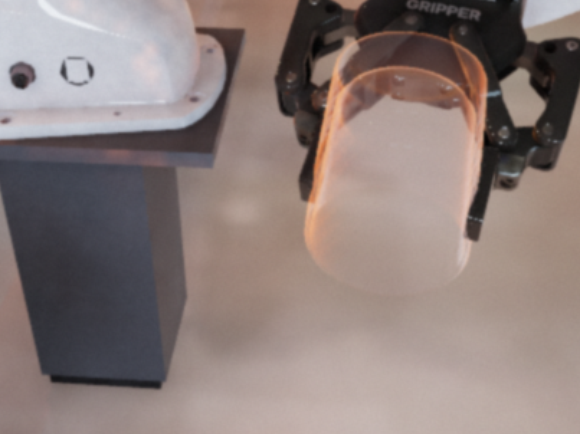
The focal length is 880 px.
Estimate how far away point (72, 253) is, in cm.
71.0
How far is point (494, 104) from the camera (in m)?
0.40
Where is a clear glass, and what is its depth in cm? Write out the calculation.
Pixel: (360, 196)
Edges: (380, 294), (413, 33)
Size in pixels = sqrt((413 - 380)^2 + (294 - 33)^2) = 263 px
Real size ≈ 11.3 cm
Depth = focal length * real size / size in pixels = 880 * 11.3 / 263 = 37.8 cm
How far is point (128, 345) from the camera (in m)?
0.77
